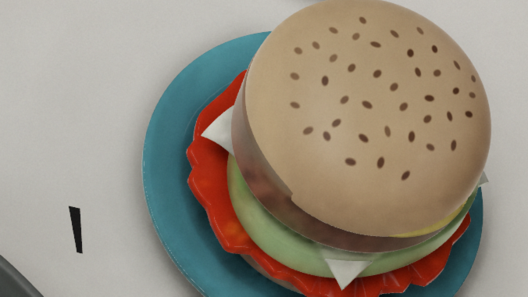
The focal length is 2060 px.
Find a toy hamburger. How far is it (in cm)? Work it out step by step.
Position in the image: (340, 206)
Endpoints: (270, 279), (423, 16)
Size in pixels = sqrt((423 - 270)**2 + (279 - 16)**2) = 304 px
Real size ~ 8.0 cm
Distance = focal length * real size / size in pixels = 2060 * 8.0 / 304 = 54.2 cm
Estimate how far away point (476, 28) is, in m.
0.625
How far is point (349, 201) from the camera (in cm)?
51.3
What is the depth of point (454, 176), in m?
0.520
